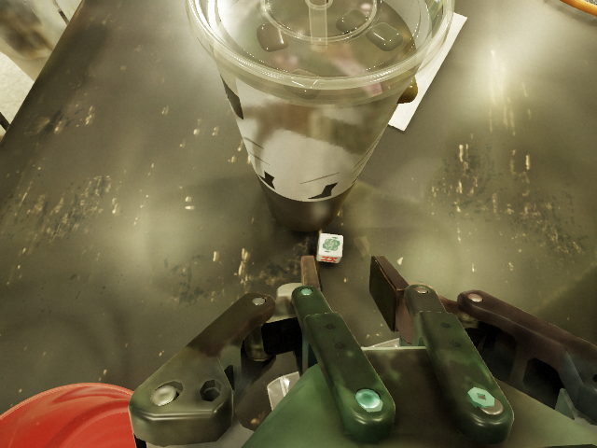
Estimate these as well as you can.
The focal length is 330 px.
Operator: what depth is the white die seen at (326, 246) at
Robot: The depth is 22.2 cm.
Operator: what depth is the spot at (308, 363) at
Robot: The depth is 10.3 cm.
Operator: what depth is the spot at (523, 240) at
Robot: The depth is 24.8 cm.
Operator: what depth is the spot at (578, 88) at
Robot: The depth is 30.8 cm.
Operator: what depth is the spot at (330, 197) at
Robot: The depth is 18.4 cm.
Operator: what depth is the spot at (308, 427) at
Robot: The depth is 7.2 cm.
